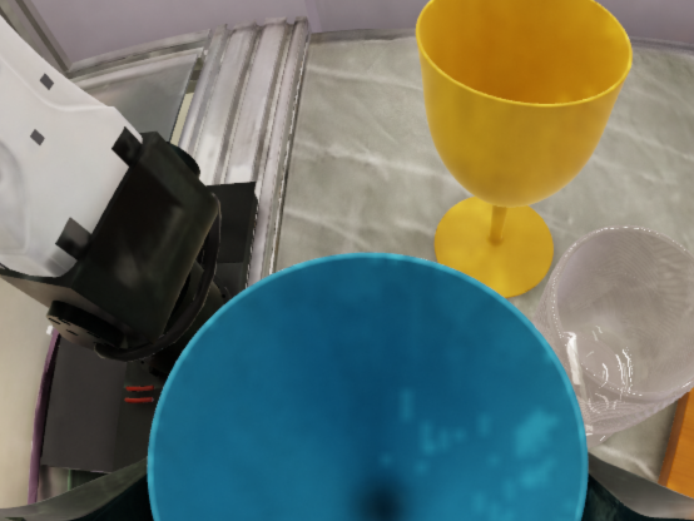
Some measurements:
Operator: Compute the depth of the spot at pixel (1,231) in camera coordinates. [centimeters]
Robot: 15.6 cm.
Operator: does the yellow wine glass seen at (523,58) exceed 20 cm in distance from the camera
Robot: Yes.
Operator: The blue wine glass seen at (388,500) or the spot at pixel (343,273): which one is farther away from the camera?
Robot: The blue wine glass seen at (388,500).
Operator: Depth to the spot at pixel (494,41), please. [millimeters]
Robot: 236 mm.
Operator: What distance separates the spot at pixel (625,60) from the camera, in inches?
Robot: 7.1 in.
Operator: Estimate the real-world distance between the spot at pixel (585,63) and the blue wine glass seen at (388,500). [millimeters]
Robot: 202 mm.
